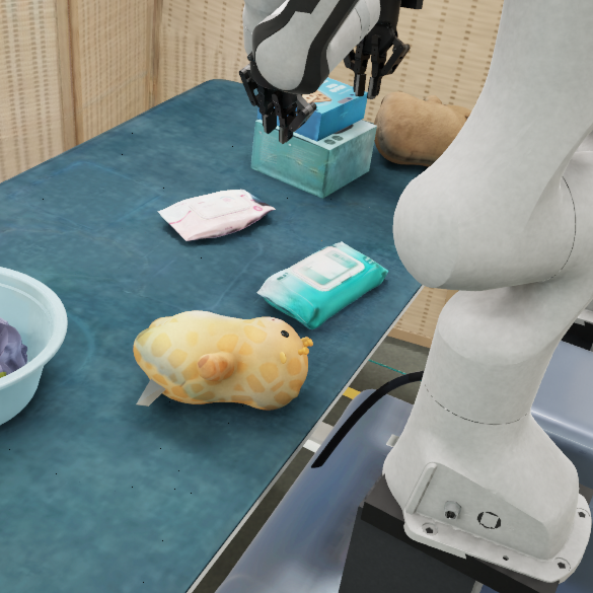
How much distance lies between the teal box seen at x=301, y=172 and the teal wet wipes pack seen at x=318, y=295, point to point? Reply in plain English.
The teal wet wipes pack seen at x=318, y=295 lies at a distance from the teal box seen at x=301, y=172 of about 39.8cm.
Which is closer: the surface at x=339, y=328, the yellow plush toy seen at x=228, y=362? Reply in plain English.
When the surface at x=339, y=328 and the yellow plush toy seen at x=228, y=362 are compared by distance to the camera, the closer is the yellow plush toy seen at x=228, y=362.
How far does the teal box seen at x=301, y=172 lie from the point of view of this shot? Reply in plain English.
From the viewpoint of this photo, the teal box seen at x=301, y=172 is 148.2cm away.
